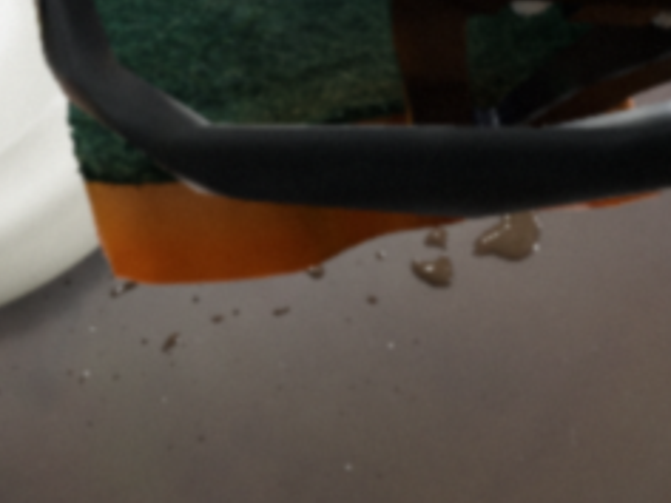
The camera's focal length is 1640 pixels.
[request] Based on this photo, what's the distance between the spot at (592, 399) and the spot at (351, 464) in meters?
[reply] 0.067 m
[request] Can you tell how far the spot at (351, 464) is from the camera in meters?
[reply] 0.442 m
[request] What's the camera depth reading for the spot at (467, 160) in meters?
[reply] 0.108 m
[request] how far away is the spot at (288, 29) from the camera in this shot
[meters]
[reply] 0.279 m
